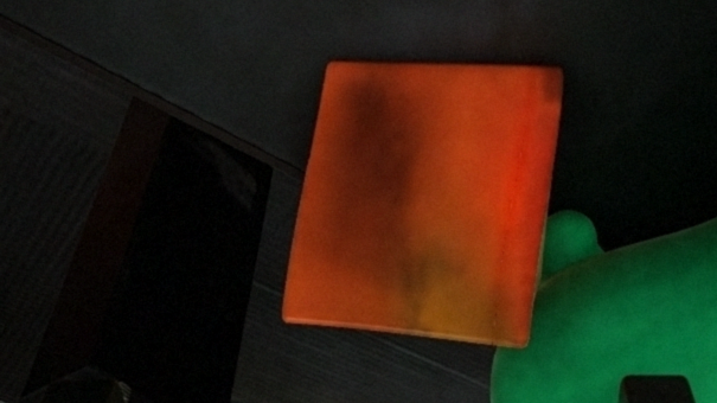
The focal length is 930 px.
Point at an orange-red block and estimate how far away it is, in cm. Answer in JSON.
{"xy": [454, 164], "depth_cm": 15.4}
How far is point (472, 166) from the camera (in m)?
0.154
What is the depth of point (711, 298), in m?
0.148
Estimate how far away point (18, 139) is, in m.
1.098
